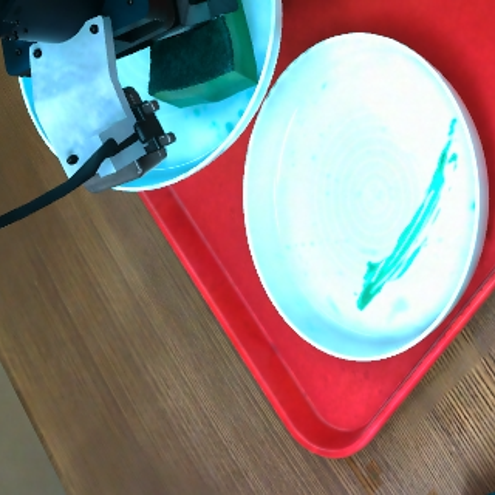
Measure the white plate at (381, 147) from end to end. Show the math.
Physical span ~ 18.4 cm
Edge pixels: (365, 32), (365, 360)
Apparent span = 360 - 32 = 328 px
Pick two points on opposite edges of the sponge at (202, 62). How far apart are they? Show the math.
Physical span ~ 6.2 cm
Edge pixels: (148, 87), (251, 40)
Apparent span = sqrt((251 - 148)**2 + (87 - 40)**2) = 113 px
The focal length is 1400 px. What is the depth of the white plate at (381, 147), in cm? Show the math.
Distance from the camera = focal length * physical span / apparent span = 1400 * 18.4 / 328 = 78.5 cm
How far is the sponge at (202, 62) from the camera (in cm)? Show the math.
Distance from the camera = focal length * physical span / apparent span = 1400 * 6.2 / 113 = 76.8 cm
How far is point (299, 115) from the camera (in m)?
0.839
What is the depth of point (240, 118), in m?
0.756
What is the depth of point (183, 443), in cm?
94.3
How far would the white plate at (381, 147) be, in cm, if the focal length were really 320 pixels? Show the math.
Distance from the camera = focal length * physical span / apparent span = 320 * 18.4 / 328 = 18.0 cm
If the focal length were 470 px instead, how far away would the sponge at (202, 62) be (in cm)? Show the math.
Distance from the camera = focal length * physical span / apparent span = 470 * 6.2 / 113 = 25.8 cm
